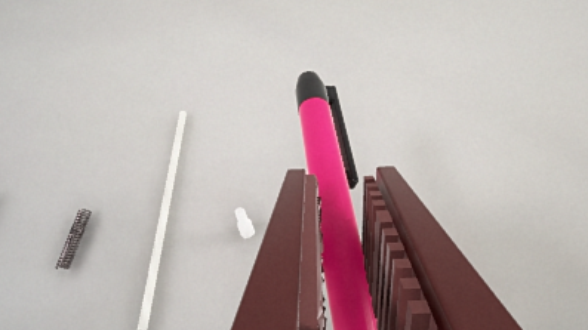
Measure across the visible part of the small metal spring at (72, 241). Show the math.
Actual span ≈ 2.3 cm
Edges: (62, 267), (86, 210)
Apparent span = √((86 − 62)² + (267 − 210)²) = 62 px
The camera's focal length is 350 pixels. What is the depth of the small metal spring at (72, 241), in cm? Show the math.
Distance = focal length × actual span ÷ apparent span = 350 × 2.3 ÷ 62 = 13.0 cm
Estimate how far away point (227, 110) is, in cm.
17.0
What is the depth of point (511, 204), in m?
0.15
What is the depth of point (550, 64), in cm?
19.4
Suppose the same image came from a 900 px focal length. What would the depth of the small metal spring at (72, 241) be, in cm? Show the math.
Distance = focal length × actual span ÷ apparent span = 900 × 2.3 ÷ 62 = 33.4 cm
